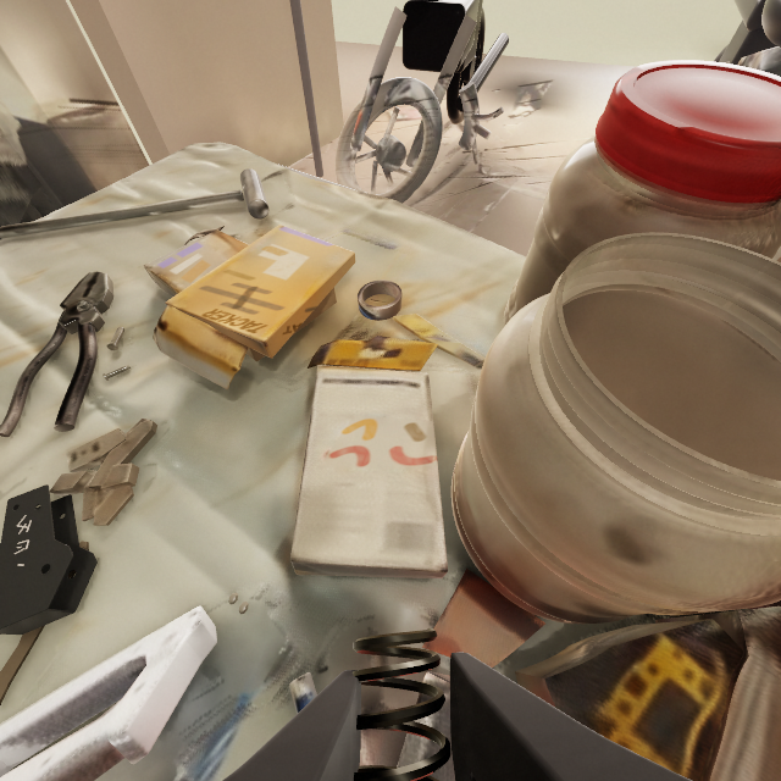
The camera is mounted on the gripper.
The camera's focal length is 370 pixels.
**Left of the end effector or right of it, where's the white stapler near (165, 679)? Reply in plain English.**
From what I can see, left.

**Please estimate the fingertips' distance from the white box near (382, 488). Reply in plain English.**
That's about 21.9 cm.

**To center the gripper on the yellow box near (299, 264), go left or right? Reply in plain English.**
Left.

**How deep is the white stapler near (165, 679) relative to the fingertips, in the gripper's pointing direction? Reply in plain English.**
Around 15.6 cm forward.

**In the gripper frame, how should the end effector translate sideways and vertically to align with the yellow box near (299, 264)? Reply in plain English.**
It's 9.9 cm left and 20.4 cm up.

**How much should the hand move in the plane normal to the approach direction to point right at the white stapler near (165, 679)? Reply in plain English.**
It's 12.8 cm left and 10.2 cm down in the gripper's frame.

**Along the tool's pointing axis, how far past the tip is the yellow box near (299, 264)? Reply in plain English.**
Approximately 32.7 cm.

